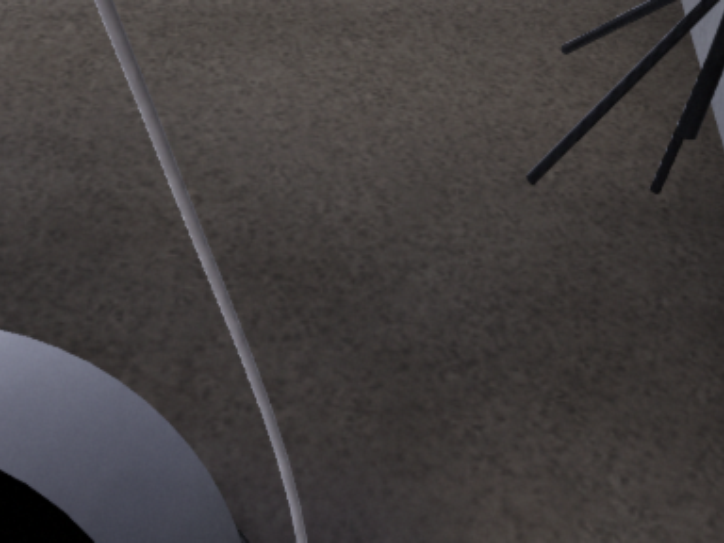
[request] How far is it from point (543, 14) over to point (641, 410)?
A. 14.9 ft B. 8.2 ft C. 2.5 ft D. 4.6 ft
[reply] C. 2.5 ft
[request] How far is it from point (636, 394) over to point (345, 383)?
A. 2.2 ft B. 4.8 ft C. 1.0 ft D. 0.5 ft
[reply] C. 1.0 ft
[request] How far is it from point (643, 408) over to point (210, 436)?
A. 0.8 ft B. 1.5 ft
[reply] B. 1.5 ft
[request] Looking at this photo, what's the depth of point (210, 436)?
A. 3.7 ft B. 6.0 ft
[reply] A. 3.7 ft
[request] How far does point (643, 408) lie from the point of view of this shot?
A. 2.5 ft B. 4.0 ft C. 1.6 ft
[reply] B. 4.0 ft
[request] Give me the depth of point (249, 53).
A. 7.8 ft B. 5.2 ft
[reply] B. 5.2 ft
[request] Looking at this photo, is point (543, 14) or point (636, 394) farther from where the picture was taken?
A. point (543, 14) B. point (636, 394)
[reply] A. point (543, 14)
